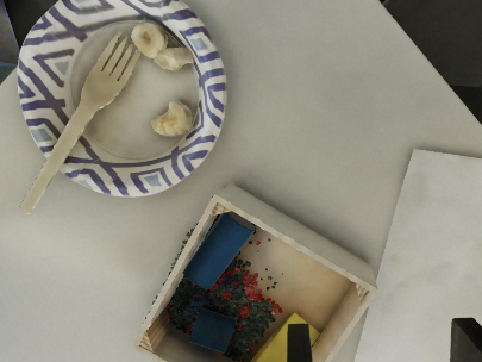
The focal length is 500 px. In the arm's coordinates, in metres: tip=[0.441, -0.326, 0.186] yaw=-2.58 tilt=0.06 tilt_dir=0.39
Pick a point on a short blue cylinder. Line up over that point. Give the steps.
Short blue cylinder: pixel (205, 330)
Spot straight below the gripper: (342, 215)
Offset right in the image ≈ -0.111 m
Offset up in the image ≈ -0.083 m
Image right, in the arm's axes = (cos(yaw), sin(yaw)) = (cos(-2.58), sin(-2.58)) = (-0.846, -0.533)
Image up, in the arm's axes = (-sin(yaw), cos(yaw)) = (0.533, -0.846)
Move = offset right × image right + offset up × image up = -0.111 × (-0.846, -0.533) + (-0.083) × (0.533, -0.846) = (0.050, 0.129) m
Goal = tip + move = (0.441, -0.326) + (0.050, 0.129) = (0.491, -0.197) m
Length of the move = √(0.050² + 0.129²) = 0.138 m
Already lined up (within 0.02 m)? 0.138 ≥ 0.02, so no
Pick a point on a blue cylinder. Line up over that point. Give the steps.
Blue cylinder: pixel (206, 264)
Spot straight below the gripper: (342, 215)
Offset right in the image ≈ -0.106 m
Offset up in the image ≈ -0.029 m
Image right, in the arm's axes = (cos(yaw), sin(yaw)) = (cos(-2.58), sin(-2.58)) = (-0.846, -0.533)
Image up, in the arm's axes = (-sin(yaw), cos(yaw)) = (0.533, -0.846)
Move = offset right × image right + offset up × image up = -0.106 × (-0.846, -0.533) + (-0.029) × (0.533, -0.846) = (0.074, 0.081) m
Goal = tip + move = (0.441, -0.326) + (0.074, 0.081) = (0.515, -0.245) m
Length of the move = √(0.074² + 0.081²) = 0.110 m
Already lined up (within 0.02 m)? 0.110 ≥ 0.02, so no
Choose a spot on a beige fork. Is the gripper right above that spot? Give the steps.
Beige fork: pixel (100, 91)
Spot straight below the gripper: (342, 215)
Offset right in the image ≈ -0.181 m
Offset up in the image ≈ 0.102 m
Image right, in the arm's axes = (cos(yaw), sin(yaw)) = (cos(-2.58), sin(-2.58)) = (-0.846, -0.533)
Image up, in the arm's axes = (-sin(yaw), cos(yaw)) = (0.533, -0.846)
Move = offset right × image right + offset up × image up = -0.181 × (-0.846, -0.533) + 0.102 × (0.533, -0.846) = (0.207, 0.010) m
Goal = tip + move = (0.441, -0.326) + (0.207, 0.010) = (0.648, -0.316) m
Length of the move = √(0.207² + 0.010²) = 0.207 m
Lined up (within 0.02 m)? 0.207 ≥ 0.02, so no
